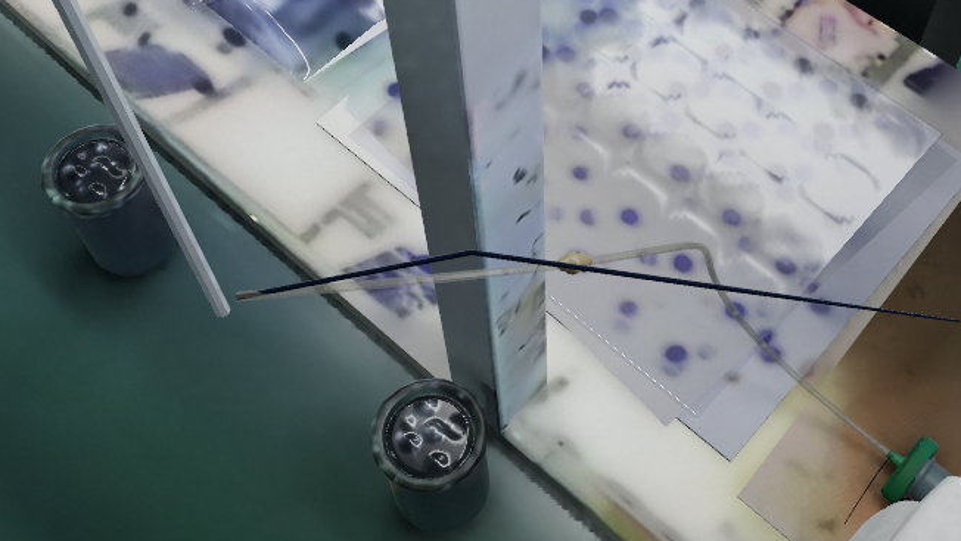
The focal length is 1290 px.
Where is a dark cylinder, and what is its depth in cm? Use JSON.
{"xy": [435, 445], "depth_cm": 72.1}
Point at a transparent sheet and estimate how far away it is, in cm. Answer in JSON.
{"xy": [889, 242], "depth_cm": 87.0}
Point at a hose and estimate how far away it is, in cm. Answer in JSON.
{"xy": [518, 269], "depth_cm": 51.9}
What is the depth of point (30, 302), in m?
0.869
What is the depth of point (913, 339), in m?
0.835
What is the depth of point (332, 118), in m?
0.922
